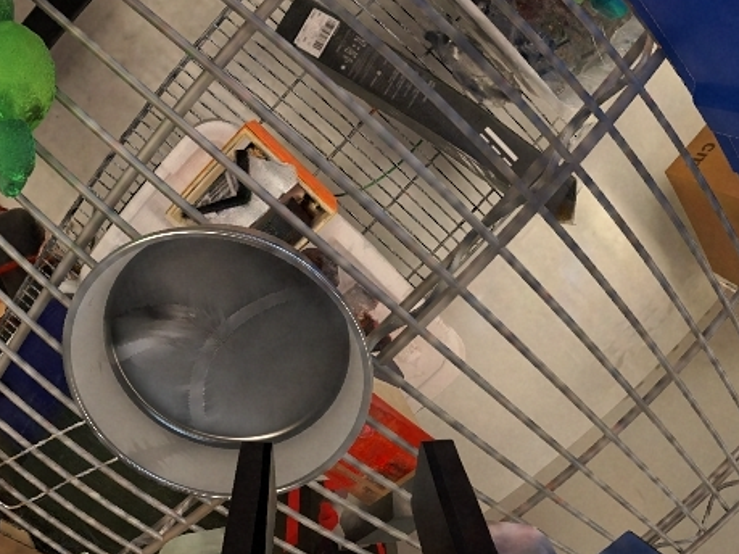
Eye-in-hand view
The camera sees the silver pot at 255,319 at a depth of 0.17 m.
Viewed through the wrist-mounted camera, the green plush toy at 12,78 is displaced vertically from the gripper's boresight by 0.09 m up.
In its own frame, the gripper should go toward the silver pot at 255,319 by 0.03 m left and 0.01 m up.
The axial distance from the jaws to the green plush toy at 12,78 is 0.05 m.
